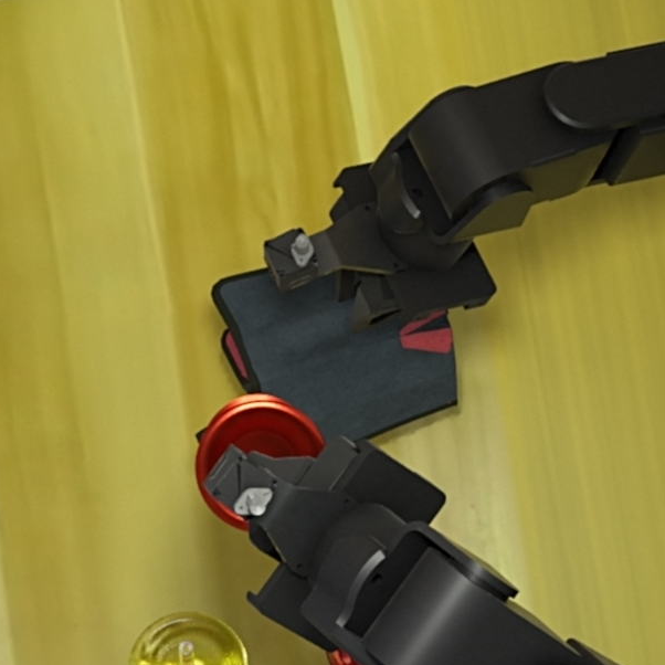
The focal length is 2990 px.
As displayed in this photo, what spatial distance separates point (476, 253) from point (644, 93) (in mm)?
148

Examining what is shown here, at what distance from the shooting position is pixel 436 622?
4.681 feet

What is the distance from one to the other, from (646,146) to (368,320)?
0.693 ft

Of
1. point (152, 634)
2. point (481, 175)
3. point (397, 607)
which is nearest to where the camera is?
point (397, 607)

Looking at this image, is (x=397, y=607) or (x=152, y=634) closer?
(x=397, y=607)

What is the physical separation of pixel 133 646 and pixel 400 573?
37.9cm

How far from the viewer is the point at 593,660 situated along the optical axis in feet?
4.905

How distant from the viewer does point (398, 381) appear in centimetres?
187.2

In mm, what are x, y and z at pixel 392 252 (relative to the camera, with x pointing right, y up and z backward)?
(35, 47, -1751)

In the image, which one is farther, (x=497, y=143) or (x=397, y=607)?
(x=497, y=143)

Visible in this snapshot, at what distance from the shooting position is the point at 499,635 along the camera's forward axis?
1434 millimetres

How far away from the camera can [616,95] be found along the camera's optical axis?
5.573 feet

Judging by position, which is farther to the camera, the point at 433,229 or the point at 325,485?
the point at 433,229

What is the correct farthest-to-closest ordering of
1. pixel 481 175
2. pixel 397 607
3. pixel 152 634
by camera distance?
1. pixel 152 634
2. pixel 481 175
3. pixel 397 607

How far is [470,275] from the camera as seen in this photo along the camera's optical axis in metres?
1.769

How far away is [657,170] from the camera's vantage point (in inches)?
69.09

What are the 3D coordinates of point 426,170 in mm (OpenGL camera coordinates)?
(54, 92, -1706)

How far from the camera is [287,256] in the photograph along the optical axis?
171.2 cm

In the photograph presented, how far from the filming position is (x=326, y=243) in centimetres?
173.6

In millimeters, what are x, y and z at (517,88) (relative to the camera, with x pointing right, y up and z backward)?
(104, 137, -1700)

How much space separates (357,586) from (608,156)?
15.60 inches

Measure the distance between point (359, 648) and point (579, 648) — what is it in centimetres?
12.6

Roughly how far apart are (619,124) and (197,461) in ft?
1.014
